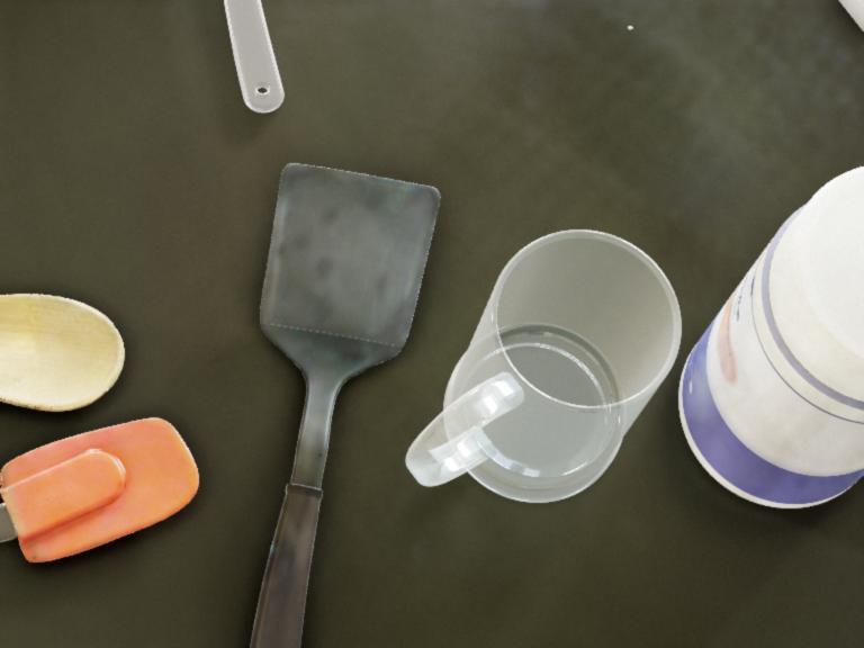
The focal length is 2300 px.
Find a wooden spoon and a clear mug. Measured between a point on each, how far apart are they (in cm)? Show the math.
Wooden spoon: pixel (64, 370), depth: about 116.5 cm
Clear mug: pixel (550, 345), depth: about 119.1 cm
Offset in the image plane: about 24.8 cm
Depth offset = 119.1 - 116.5 = 2.6 cm
Straight-line distance = sqrt(offset in the image plane^2 + depth offset^2) = sqrt(24.8^2 + 2.6^2) = 24.9 cm
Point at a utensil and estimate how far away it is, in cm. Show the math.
Location: (258, 46)
Edge pixels: (234, 59), (273, 49)
Apparent size = sqrt((273 - 234)^2 + (59 - 49)^2) = 40 px
True size: about 2.2 cm
Depth = focal length * true size / apparent size = 2300 * 2.2 / 40 = 126.5 cm
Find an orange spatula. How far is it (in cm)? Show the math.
Location: (66, 482)
Edge pixels: (75, 435), (110, 540)
Apparent size = sqrt((110 - 75)^2 + (540 - 435)^2) = 111 px
True size: about 5.8 cm
Depth = focal length * true size / apparent size = 2300 * 5.8 / 111 = 120.2 cm
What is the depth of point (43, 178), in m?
1.205
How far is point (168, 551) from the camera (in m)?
1.147
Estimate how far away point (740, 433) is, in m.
1.129
